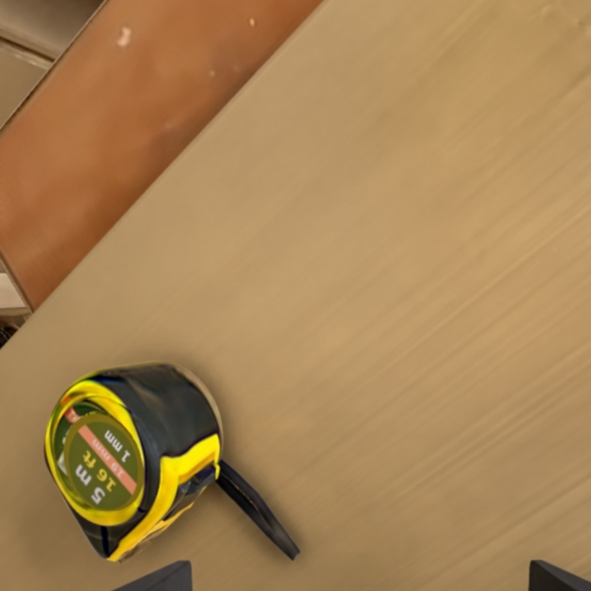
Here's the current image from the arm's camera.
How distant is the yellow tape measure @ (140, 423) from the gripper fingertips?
4.8 inches

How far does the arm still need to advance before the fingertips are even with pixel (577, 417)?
3.1 inches

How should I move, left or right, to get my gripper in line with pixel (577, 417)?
Right

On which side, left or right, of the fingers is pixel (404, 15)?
Right

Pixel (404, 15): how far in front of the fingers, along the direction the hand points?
4.7 inches

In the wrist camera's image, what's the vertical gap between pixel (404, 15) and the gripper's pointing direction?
Up by 6.1 inches

